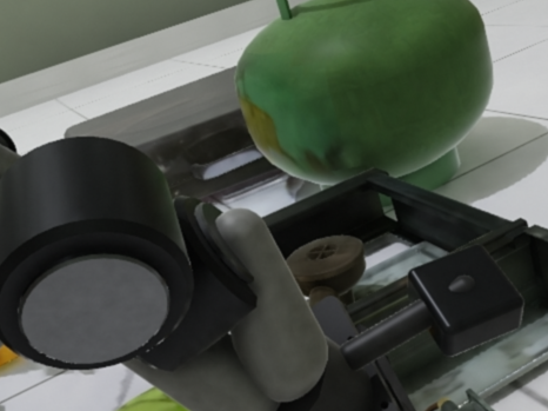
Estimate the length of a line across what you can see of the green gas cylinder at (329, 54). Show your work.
Physical size ≈ 28.1 cm
Opposite edges: (242, 54), (490, 54)
Size in the image = 490 − 242 = 248 px
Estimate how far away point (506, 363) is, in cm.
54.9
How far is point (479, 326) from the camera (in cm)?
34.5
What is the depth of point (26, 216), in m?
0.238
